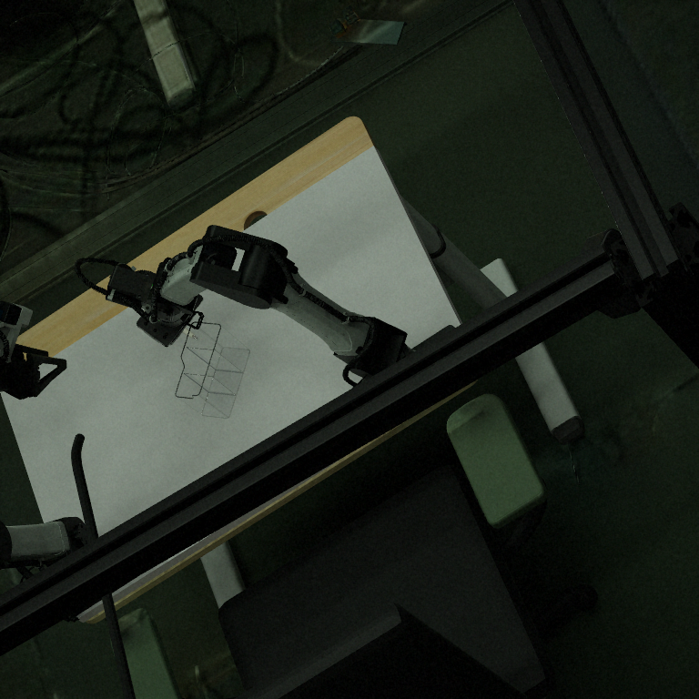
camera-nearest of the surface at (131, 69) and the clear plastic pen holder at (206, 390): clear plastic pen holder at (206, 390)
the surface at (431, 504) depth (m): 4.39
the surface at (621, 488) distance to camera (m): 4.75
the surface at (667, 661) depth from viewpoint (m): 4.56
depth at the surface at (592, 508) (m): 4.76
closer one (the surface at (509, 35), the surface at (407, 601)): surface at (407, 601)
